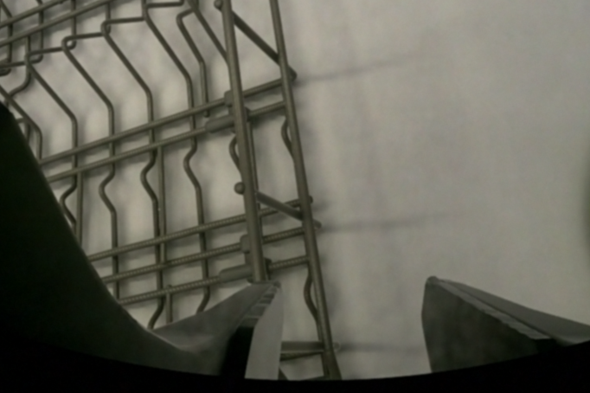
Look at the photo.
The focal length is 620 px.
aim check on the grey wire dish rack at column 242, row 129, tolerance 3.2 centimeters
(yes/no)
no
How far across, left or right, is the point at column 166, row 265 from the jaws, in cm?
left: 8.7 centimeters
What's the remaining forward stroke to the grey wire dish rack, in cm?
11.0 centimeters
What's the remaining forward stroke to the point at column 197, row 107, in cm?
21.4 centimeters
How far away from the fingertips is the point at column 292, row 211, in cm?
14.9 centimeters
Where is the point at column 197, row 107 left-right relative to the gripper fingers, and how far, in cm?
left: 7.5 centimeters
